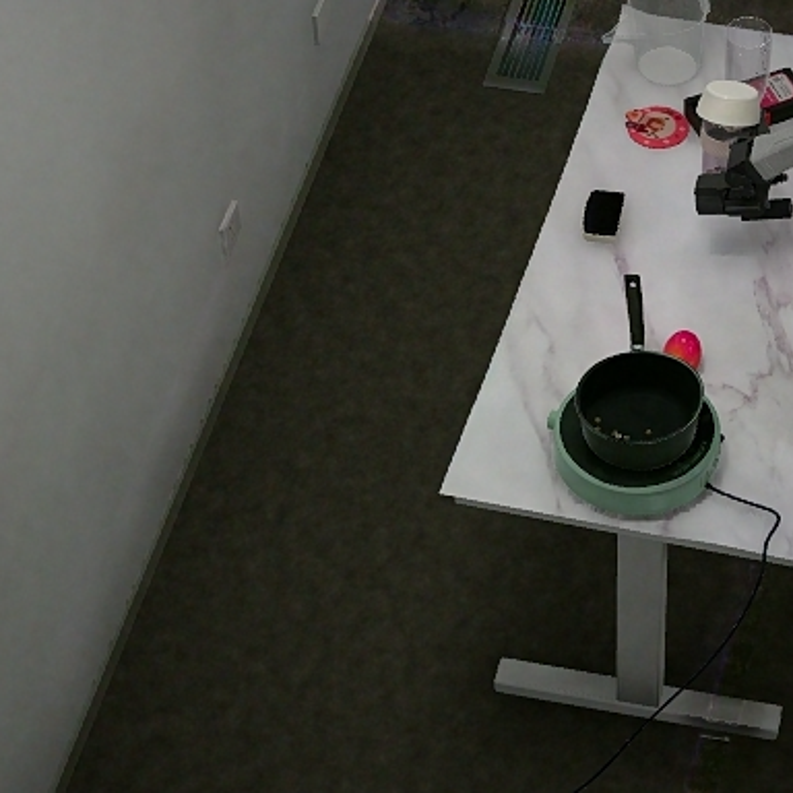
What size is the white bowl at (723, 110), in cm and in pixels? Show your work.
Real size: about 10.7 cm
Opposite edges: (698, 103), (759, 103)
Apparent size = 759 - 698 = 61 px
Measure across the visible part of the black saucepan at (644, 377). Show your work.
Real size: about 18.1 cm
Opposite edges: (601, 359), (702, 402)
Apparent size = sqrt((702 - 601)^2 + (402 - 359)^2) = 110 px
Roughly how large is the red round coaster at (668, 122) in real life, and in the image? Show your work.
Real size: about 11.6 cm
Opposite edges: (626, 127), (689, 127)
Apparent size = 689 - 626 = 63 px
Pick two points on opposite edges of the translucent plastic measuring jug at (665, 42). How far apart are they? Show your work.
Real size: about 19.1 cm
Opposite edges: (603, 42), (701, 42)
Apparent size = 701 - 603 = 98 px
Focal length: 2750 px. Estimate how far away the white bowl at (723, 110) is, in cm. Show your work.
Distance = focal length * real size / apparent size = 2750 * 10.7 / 61 = 482.4 cm
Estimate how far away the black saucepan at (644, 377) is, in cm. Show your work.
Distance = focal length * real size / apparent size = 2750 * 18.1 / 110 = 452.5 cm
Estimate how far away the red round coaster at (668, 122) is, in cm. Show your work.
Distance = focal length * real size / apparent size = 2750 * 11.6 / 63 = 506.3 cm
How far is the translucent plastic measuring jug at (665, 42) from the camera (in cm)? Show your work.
Distance = focal length * real size / apparent size = 2750 * 19.1 / 98 = 536.0 cm
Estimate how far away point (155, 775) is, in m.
5.004
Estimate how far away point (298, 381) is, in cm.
564.8
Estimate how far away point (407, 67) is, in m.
6.292
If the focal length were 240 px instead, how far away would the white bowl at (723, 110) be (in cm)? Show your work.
Distance = focal length * real size / apparent size = 240 * 10.7 / 61 = 42.1 cm
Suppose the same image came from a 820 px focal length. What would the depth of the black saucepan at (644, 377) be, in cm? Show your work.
Distance = focal length * real size / apparent size = 820 * 18.1 / 110 = 134.9 cm
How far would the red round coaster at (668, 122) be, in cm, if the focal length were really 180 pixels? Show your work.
Distance = focal length * real size / apparent size = 180 * 11.6 / 63 = 33.1 cm
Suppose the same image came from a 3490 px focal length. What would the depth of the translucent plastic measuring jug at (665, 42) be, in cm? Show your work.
Distance = focal length * real size / apparent size = 3490 * 19.1 / 98 = 680.2 cm
